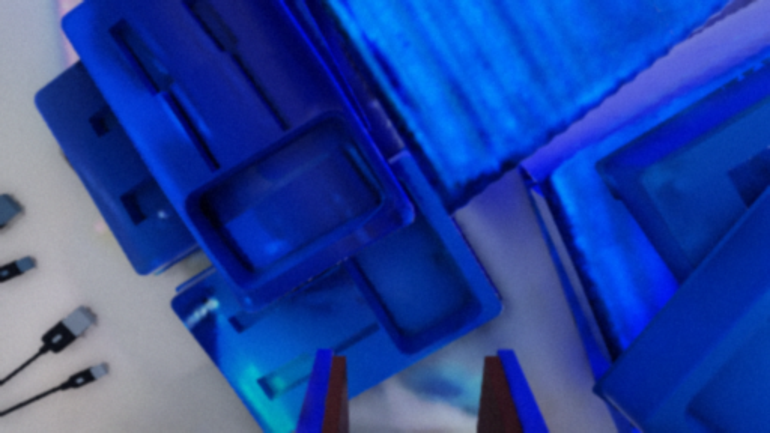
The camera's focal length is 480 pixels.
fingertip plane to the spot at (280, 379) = 11.3 cm
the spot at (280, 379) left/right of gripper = Left
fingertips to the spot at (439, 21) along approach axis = 7.3 cm
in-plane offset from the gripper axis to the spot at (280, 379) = 6.3 cm left, then 10.4 cm down
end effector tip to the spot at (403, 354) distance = 14.0 cm
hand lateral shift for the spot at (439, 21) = 1.0 cm right
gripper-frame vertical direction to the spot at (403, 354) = Down
